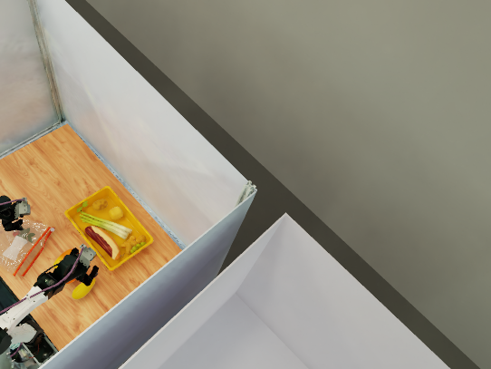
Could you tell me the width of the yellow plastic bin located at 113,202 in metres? around 0.25 metres
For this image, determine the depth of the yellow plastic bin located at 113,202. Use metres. around 2.34 metres
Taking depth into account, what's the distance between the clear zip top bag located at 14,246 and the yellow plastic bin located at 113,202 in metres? around 0.50 metres
